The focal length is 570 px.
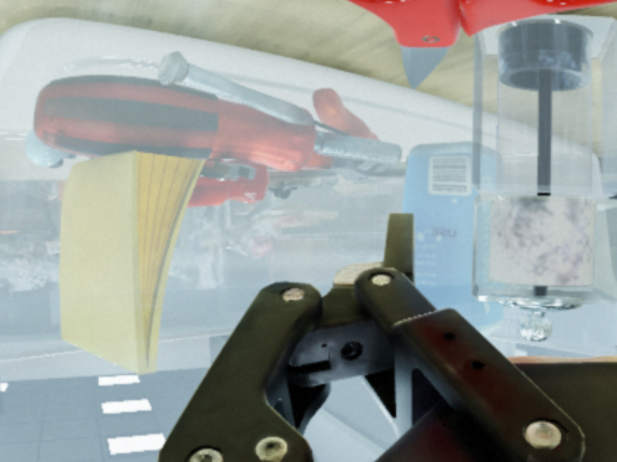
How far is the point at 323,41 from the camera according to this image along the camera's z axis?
0.178 m

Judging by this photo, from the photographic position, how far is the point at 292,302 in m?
0.117

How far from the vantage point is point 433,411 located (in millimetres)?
87

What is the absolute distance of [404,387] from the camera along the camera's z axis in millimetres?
104

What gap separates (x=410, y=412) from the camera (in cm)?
10.3

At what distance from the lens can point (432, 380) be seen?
0.090 m

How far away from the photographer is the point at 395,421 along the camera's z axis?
4.47 inches

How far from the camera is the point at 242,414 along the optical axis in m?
0.088
